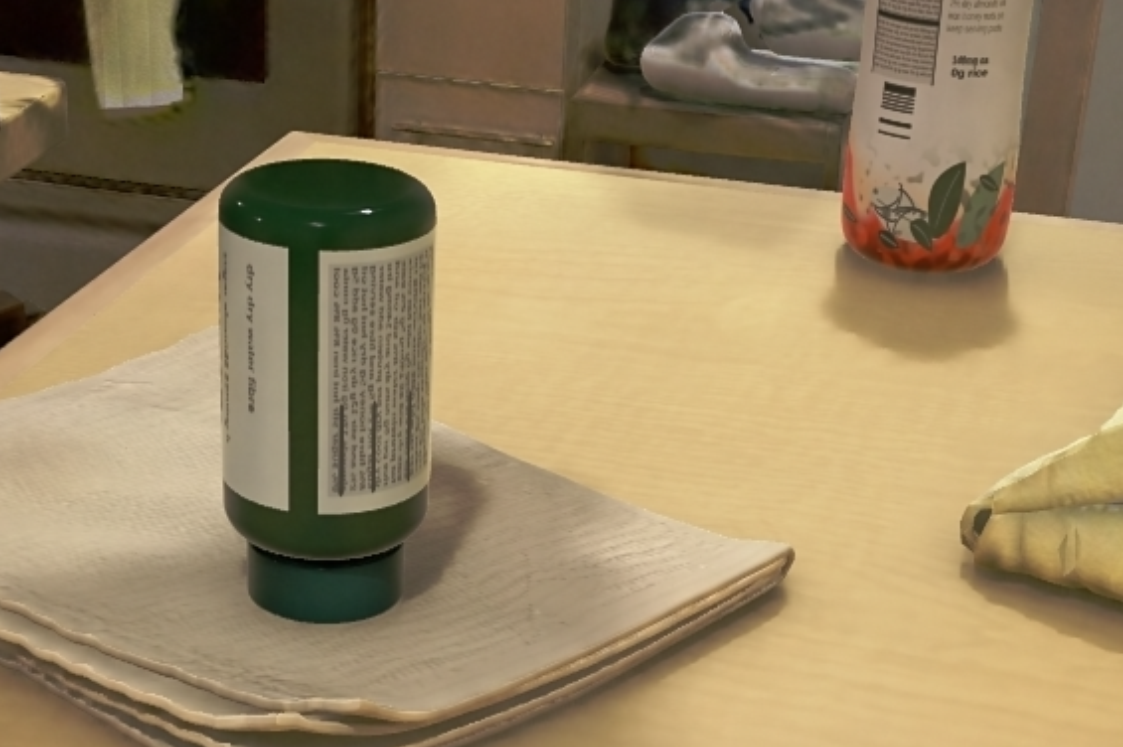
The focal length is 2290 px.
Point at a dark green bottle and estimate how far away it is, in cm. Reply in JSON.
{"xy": [364, 320], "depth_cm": 51.6}
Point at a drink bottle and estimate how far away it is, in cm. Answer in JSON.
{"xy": [964, 50], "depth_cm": 81.8}
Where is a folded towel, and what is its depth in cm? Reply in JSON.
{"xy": [142, 557], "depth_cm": 58.1}
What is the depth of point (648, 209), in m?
0.92
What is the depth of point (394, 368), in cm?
52.6
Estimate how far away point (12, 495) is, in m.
0.61
